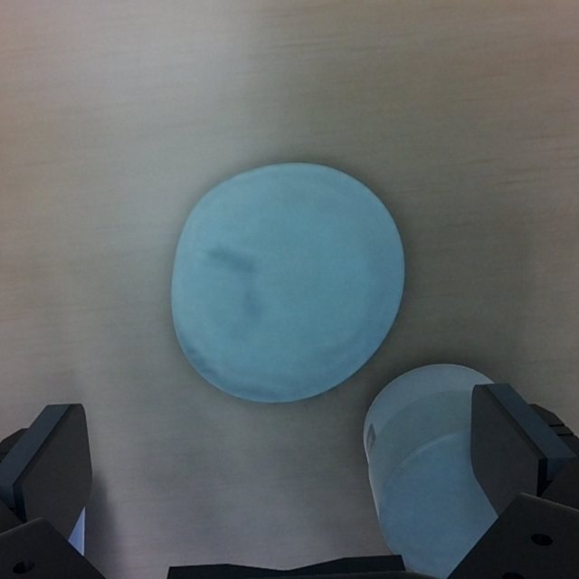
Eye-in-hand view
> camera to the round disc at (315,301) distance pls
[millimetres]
About 214mm
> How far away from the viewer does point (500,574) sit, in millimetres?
About 74mm
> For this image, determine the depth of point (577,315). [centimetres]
About 22.2cm
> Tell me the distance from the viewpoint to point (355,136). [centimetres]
About 20.0cm
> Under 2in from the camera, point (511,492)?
No
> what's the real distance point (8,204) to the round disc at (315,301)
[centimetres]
About 9.9cm
